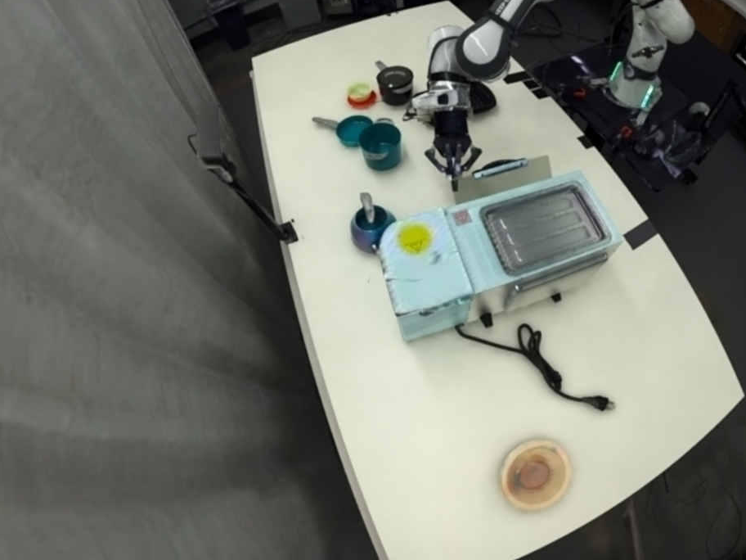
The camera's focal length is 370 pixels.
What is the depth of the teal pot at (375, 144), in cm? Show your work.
True size: about 13.9 cm
Edges: (374, 122), (390, 169)
Size in pixels = sqrt((390 - 374)^2 + (169 - 122)^2) = 50 px
Distance from the camera = focal length * true size / size in pixels = 370 * 13.9 / 50 = 102.9 cm
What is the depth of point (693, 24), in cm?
64.3
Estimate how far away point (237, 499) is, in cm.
48.6
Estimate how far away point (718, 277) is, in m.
1.450
